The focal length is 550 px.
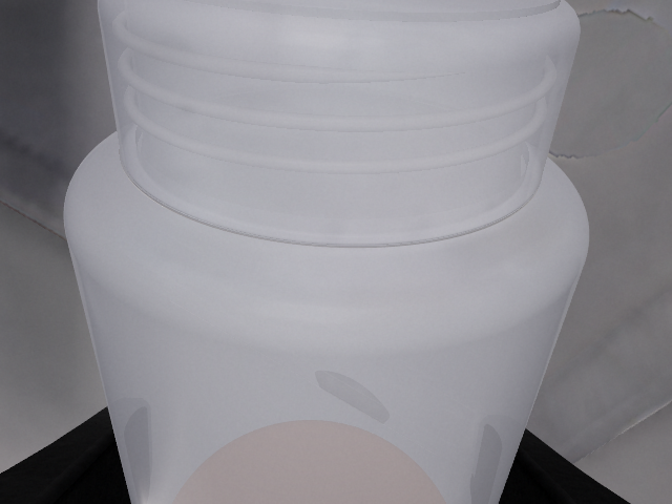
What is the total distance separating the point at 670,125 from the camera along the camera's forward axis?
3.69 inches

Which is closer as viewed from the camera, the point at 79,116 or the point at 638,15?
the point at 638,15

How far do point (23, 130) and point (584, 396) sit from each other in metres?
0.151

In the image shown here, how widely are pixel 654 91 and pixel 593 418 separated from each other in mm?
73

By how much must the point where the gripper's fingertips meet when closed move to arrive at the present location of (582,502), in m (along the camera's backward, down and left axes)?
(0.035, -0.003, -0.041)

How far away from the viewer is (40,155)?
0.471 feet

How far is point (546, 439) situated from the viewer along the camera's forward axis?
0.445 feet

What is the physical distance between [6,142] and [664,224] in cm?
15.4

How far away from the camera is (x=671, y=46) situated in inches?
3.44

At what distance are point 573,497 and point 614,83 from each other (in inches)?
2.63

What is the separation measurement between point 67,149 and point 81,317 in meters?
0.069

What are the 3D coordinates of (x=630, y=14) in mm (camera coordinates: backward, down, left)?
(-87, -37, -46)

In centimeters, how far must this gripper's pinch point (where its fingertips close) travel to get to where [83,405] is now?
14.2

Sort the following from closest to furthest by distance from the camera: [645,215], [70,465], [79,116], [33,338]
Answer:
[70,465] → [645,215] → [79,116] → [33,338]

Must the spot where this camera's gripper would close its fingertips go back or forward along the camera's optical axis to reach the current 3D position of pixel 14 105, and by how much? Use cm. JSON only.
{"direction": "forward", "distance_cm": 2.0}

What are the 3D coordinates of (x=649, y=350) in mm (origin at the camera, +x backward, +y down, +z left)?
(-114, 20, -65)

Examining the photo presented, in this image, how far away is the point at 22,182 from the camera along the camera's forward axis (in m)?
0.144

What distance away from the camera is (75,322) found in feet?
0.621

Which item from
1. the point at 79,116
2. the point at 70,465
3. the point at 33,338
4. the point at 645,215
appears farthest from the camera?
the point at 33,338

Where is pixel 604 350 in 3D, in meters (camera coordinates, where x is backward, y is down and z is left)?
(-0.122, 0.022, -0.059)

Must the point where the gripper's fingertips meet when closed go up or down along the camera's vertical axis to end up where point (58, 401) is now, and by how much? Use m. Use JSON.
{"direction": "down", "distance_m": 0.020}

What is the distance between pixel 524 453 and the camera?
9.7 cm

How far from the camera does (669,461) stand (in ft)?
0.462

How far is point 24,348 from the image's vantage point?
209mm

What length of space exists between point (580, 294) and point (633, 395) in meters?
0.025

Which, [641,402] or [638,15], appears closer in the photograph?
[638,15]

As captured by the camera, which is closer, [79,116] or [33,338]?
[79,116]
